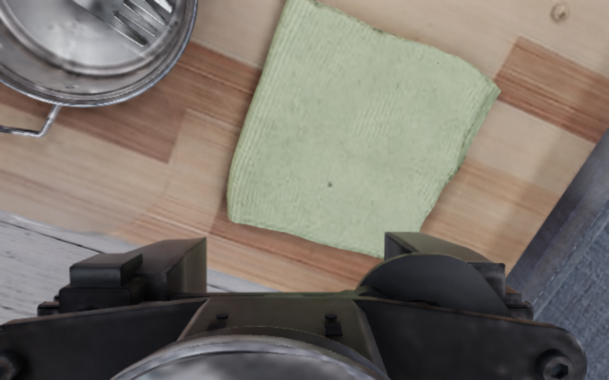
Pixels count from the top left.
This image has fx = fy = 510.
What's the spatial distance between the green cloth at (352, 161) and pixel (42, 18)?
148 mm
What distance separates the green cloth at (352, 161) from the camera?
It's 244 mm away.
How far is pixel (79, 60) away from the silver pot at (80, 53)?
3 mm or so.
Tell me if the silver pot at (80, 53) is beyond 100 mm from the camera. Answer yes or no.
yes
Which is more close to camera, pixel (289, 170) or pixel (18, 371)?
pixel (18, 371)
